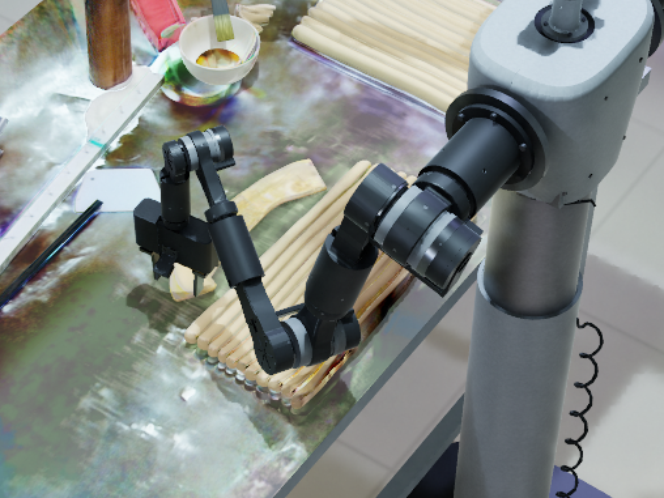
**what depth is the yellow dough strip @ (x=272, y=184) at**
Roughly 3.88 m.

**Measure the straight-line distance from the yellow dough strip @ (x=272, y=184) to the brown wooden rolling pin @ (x=110, y=11).**
0.43 m

**The brown wooden rolling pin @ (x=110, y=11) — depth?**
I'd estimate 3.91 m.

